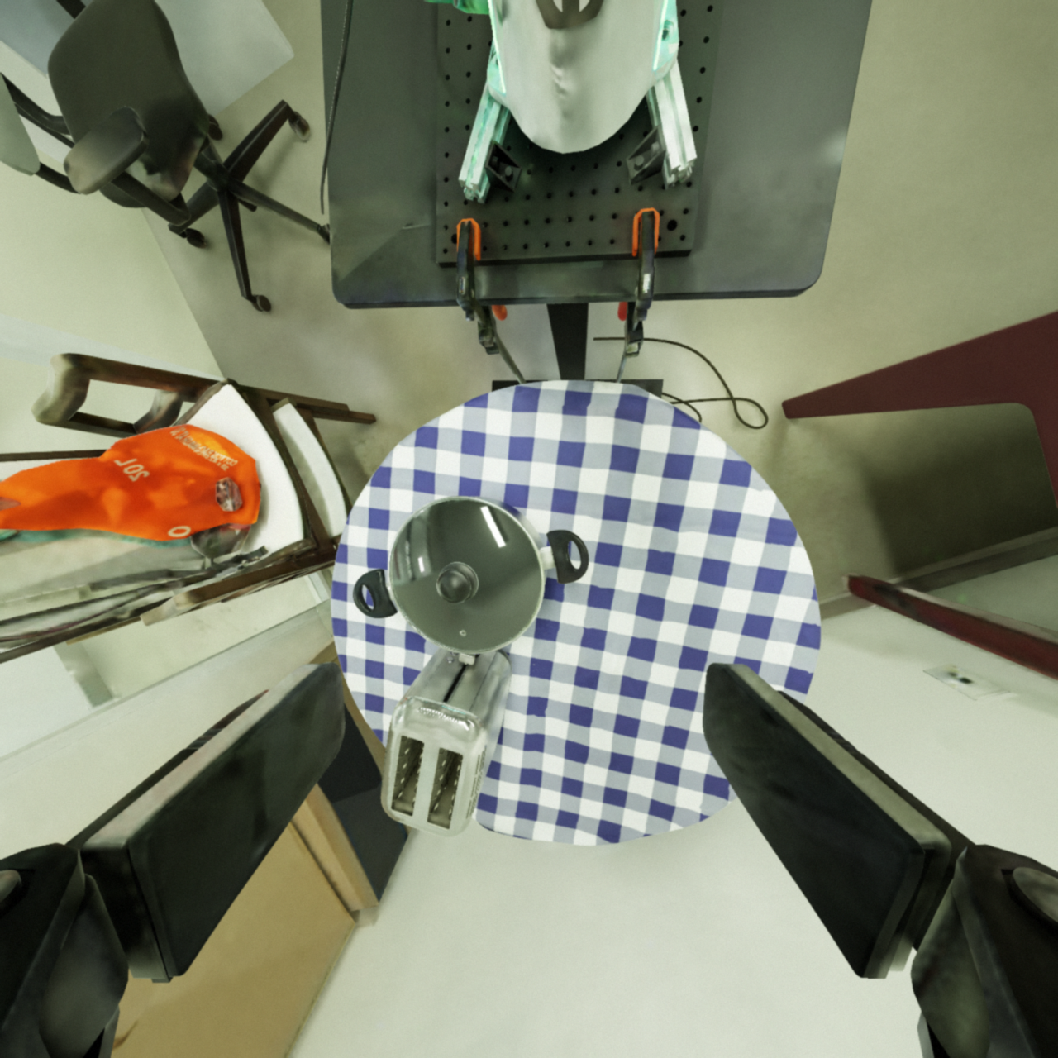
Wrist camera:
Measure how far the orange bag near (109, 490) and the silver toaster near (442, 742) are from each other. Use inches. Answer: ~38.7 in
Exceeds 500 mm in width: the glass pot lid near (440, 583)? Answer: no
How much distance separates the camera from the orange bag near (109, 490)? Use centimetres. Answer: ~72.8 cm
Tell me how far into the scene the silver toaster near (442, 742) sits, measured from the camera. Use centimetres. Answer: ~43.5 cm
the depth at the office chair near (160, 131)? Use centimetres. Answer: ~87.3 cm
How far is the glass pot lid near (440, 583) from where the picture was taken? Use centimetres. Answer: ~43.2 cm
